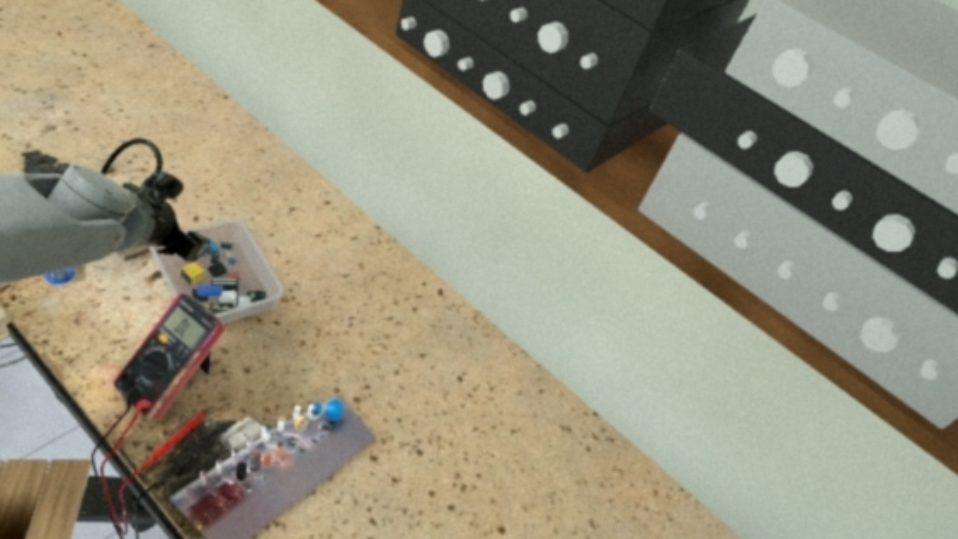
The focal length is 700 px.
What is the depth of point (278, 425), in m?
1.04
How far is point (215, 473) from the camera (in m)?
0.98
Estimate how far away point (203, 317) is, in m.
1.02
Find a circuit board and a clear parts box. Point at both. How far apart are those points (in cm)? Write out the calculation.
Circuit board: pixel (216, 510), depth ≈ 94.5 cm
Clear parts box: pixel (259, 281), depth ≈ 124.7 cm
Gap in the image plane ≈ 29.5 cm
Depth gap = 124.7 - 94.5 = 30.2 cm
Straight-line distance = √(gap in the image plane² + depth gap²) = √(29.5² + 30.2²) = 42.2 cm
